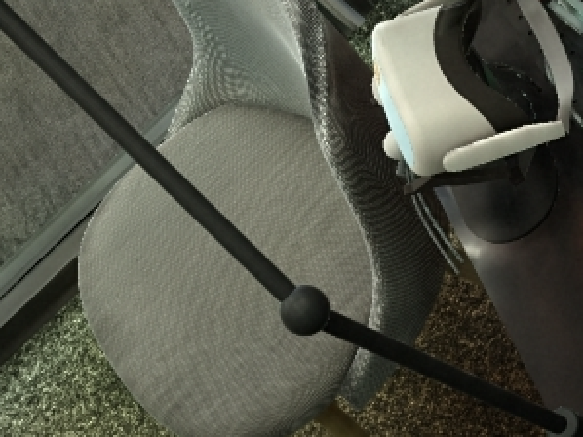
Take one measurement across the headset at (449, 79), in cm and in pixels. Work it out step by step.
True size ≈ 18.1 cm
Edges: (382, 102), (561, 42)
Apparent size = √((561 - 382)² + (102 - 42)²) = 189 px
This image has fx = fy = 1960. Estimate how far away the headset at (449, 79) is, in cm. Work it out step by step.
Distance = focal length · true size / apparent size = 1960 · 18.1 / 189 = 187.7 cm
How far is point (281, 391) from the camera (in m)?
2.40
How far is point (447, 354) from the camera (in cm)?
291.0
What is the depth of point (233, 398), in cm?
241.9
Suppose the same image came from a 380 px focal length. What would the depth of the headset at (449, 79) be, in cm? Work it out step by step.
Distance = focal length · true size / apparent size = 380 · 18.1 / 189 = 36.4 cm
